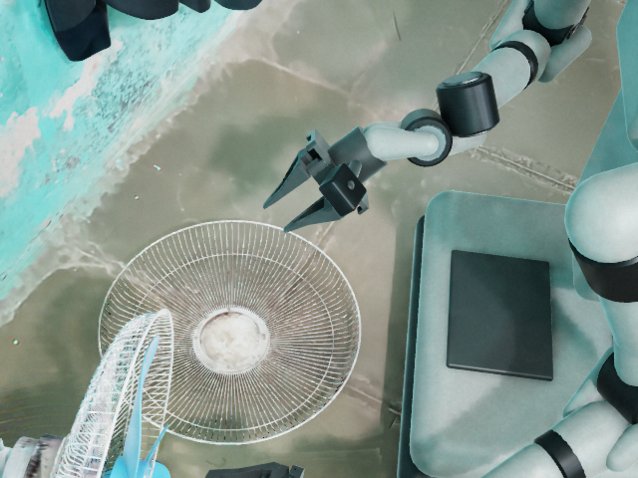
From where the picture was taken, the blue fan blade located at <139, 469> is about 0.96 m away.
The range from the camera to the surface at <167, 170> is 1.67 m.
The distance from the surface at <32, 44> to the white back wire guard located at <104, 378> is 0.58 m.
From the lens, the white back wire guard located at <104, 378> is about 0.98 m away.
